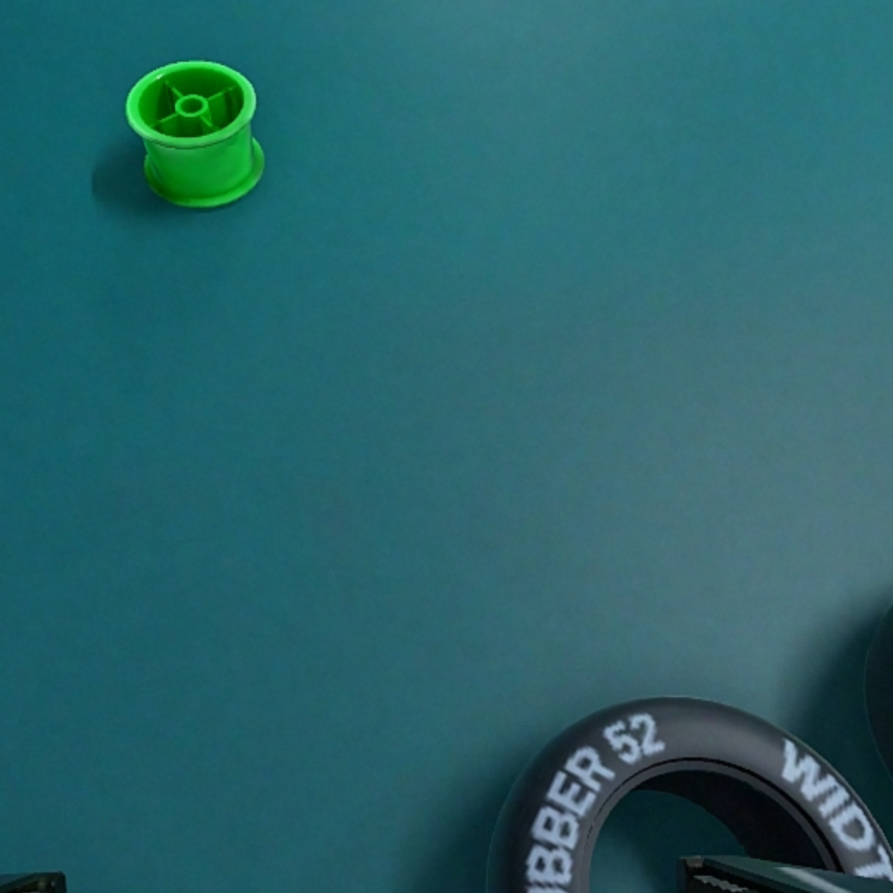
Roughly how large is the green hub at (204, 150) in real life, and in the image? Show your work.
Physical size ≈ 3.0 cm
Edge pixels: (178, 63), (220, 204)
Size in pixels = √((220 - 178)² + (204 - 63)²) = 147 px
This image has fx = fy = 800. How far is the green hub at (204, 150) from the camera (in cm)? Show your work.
Depth = focal length · physical size / size in pixels = 800 · 3.0 / 147 = 16.3 cm
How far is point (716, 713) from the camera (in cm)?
10.3
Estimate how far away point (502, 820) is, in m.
0.10
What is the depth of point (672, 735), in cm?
10.1
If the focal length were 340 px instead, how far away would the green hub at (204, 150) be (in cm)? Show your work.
Depth = focal length · physical size / size in pixels = 340 · 3.0 / 147 = 6.9 cm
